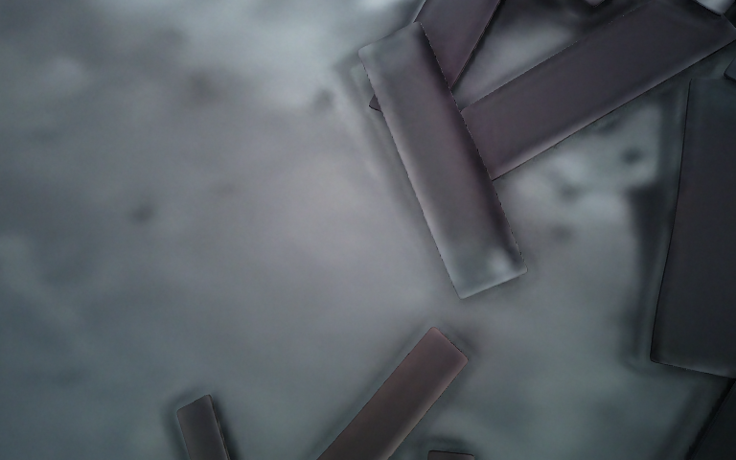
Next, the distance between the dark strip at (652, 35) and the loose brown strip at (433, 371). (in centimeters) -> 9.0
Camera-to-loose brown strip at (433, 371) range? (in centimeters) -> 12.0
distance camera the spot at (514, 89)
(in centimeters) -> 12.9
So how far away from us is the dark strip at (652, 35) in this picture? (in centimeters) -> 12.4
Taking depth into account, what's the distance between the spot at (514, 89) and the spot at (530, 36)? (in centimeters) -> 1.6
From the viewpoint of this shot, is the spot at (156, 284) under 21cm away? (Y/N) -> Y.
